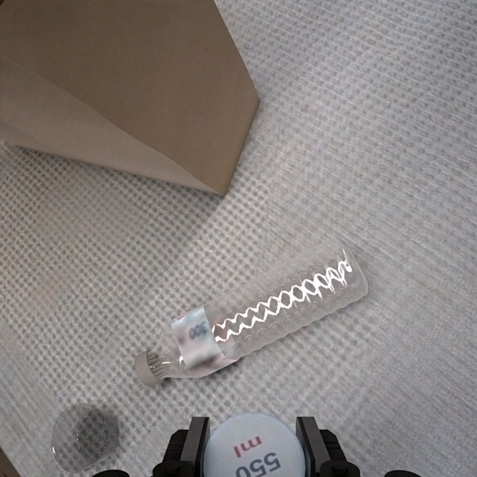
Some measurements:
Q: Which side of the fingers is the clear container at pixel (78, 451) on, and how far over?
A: Lining my fingers up with the clear container at pixel (78, 451) takes a sideways move of 15.3 centimetres left.
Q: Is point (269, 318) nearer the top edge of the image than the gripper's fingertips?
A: Yes.
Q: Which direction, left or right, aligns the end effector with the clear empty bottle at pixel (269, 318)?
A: Relative to the gripper, the clear empty bottle at pixel (269, 318) is on the right.
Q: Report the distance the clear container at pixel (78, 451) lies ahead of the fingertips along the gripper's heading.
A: The clear container at pixel (78, 451) lies ahead of the gripper tips, along the gripper axis, by 25.8 centimetres.
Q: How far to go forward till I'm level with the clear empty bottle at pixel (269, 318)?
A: The along-axis distance from the fingertips to the clear empty bottle at pixel (269, 318) works out to 19.6 centimetres.
